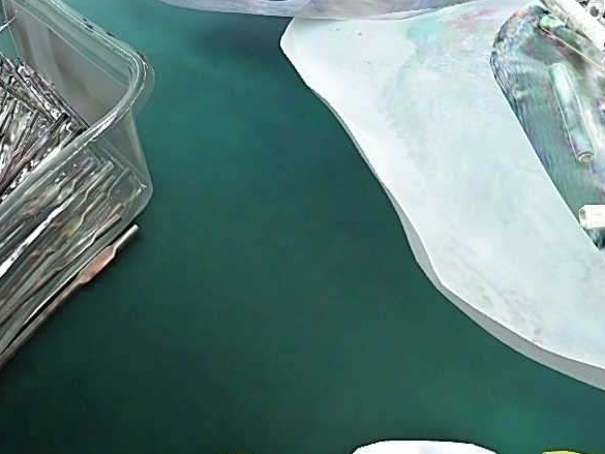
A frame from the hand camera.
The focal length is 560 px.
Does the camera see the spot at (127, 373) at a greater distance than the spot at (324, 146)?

no

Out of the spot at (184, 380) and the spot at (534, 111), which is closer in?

the spot at (184, 380)

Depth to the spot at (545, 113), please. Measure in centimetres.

14.7 centimetres

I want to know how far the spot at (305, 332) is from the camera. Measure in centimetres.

13.3 centimetres

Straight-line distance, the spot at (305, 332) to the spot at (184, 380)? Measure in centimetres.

3.2 centimetres

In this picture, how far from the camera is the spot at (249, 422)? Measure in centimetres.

12.2 centimetres

